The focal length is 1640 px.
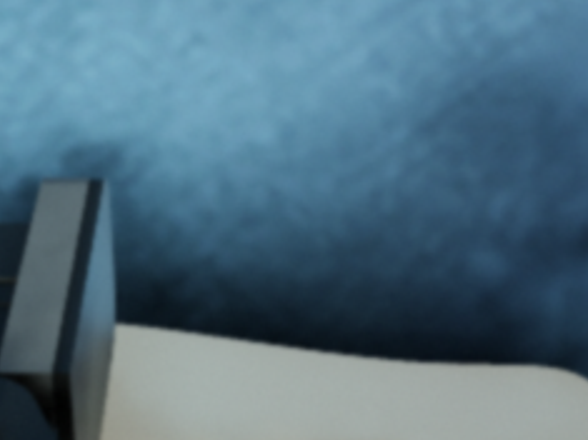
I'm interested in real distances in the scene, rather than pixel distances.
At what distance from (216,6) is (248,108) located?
0.013 metres

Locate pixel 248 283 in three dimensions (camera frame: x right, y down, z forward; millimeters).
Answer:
(-5, 8, 196)

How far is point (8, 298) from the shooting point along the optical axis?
0.531 feet

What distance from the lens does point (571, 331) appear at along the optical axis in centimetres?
20.0

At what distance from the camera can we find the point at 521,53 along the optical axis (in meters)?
0.180

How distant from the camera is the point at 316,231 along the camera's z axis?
192 millimetres

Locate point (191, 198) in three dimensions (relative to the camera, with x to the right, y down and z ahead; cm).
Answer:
(-1.2, -0.2, 18.9)

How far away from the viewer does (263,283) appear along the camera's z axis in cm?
19.6

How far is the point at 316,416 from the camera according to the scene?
18.3 cm

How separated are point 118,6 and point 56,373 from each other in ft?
0.157

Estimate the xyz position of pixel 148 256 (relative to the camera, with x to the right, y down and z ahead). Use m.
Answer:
(-0.017, 0.004, 0.193)

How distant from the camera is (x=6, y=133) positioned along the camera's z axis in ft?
0.605

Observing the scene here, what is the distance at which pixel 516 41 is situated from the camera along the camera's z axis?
17.9 cm

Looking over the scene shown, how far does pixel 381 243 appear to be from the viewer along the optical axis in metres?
0.193
